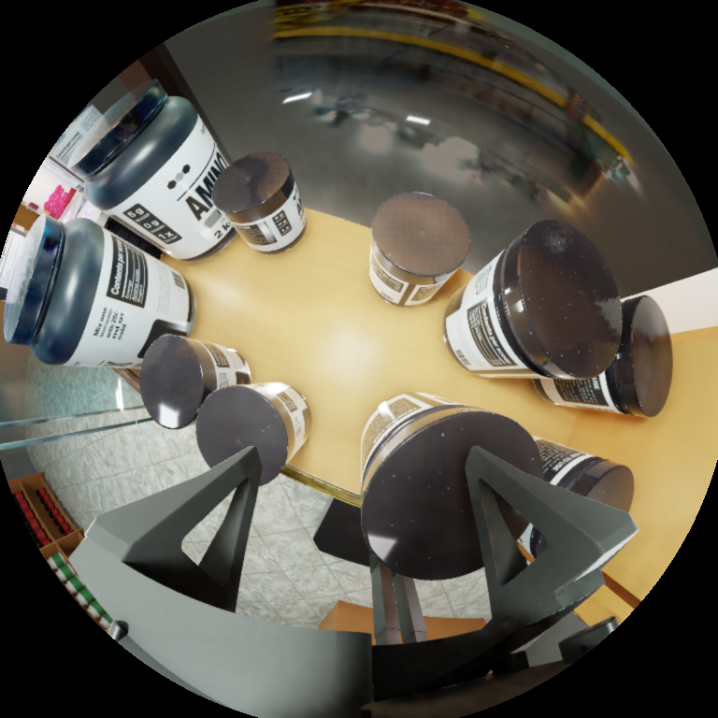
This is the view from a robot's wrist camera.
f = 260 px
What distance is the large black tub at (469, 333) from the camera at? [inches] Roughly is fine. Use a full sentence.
The distance between the lens and the large black tub at (469, 333) is 9 inches.
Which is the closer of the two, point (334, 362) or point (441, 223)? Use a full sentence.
Out of point (334, 362) and point (441, 223), closest to the camera is point (441, 223).
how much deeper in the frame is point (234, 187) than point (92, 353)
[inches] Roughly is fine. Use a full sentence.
Relative to point (92, 353), point (234, 187) is further back by 2 inches.
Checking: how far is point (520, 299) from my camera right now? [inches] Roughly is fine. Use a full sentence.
Point (520, 299) is at a depth of 5 inches.
